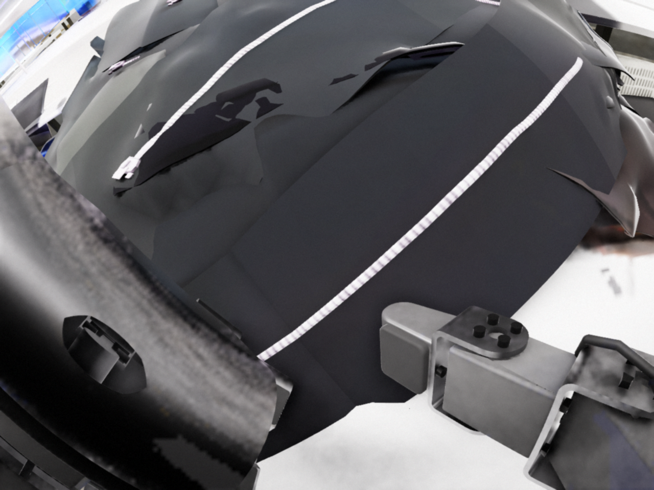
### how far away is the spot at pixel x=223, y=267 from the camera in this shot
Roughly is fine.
14 centimetres.

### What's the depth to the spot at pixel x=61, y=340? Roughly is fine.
1 centimetre.

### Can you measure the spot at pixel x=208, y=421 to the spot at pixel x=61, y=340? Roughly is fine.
1 centimetre.

